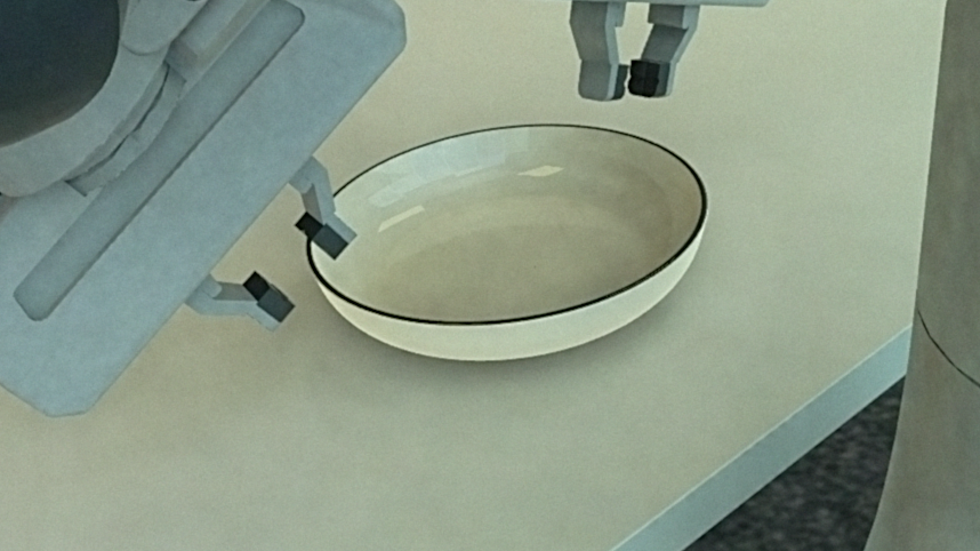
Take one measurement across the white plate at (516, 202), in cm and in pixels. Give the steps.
Physical span ≈ 17.8 cm
Opposite edges: (310, 270), (708, 214)
Apparent span = √((708 - 310)² + (270 - 214)²) = 402 px
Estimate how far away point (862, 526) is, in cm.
128.4
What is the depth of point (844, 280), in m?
0.446
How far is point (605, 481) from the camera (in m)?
0.368
